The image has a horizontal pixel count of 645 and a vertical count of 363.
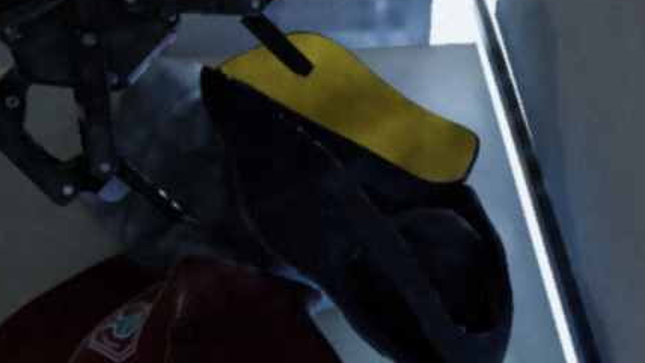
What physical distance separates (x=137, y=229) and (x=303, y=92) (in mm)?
133

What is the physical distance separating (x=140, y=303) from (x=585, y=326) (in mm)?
227

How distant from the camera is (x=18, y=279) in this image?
0.542 metres

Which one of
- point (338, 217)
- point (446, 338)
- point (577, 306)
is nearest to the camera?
point (446, 338)

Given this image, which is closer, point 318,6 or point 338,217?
point 338,217

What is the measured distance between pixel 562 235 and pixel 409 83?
8.36 inches

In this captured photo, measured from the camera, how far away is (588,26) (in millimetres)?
438

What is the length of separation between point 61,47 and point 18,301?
0.692 feet

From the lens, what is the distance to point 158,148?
1.820 ft

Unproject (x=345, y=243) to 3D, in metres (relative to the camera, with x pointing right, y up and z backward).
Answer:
(0.013, -0.034, -0.490)

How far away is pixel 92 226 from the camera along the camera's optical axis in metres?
0.573

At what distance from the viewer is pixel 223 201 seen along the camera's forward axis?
491mm

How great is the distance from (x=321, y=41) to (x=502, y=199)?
0.512ft

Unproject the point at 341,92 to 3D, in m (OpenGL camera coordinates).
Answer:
(0.012, 0.058, -0.577)

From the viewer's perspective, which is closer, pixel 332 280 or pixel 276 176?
pixel 332 280

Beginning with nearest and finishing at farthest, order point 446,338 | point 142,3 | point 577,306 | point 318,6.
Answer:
point 446,338 < point 142,3 < point 577,306 < point 318,6

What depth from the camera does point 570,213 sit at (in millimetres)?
482

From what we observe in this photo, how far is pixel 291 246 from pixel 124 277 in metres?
0.170

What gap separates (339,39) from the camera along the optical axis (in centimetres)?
70.2

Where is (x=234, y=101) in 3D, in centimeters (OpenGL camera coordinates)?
(-4.5, 4.1, -45.4)

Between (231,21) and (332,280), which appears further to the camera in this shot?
(231,21)

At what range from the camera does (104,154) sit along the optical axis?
1.287 feet

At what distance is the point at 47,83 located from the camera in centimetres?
38.2
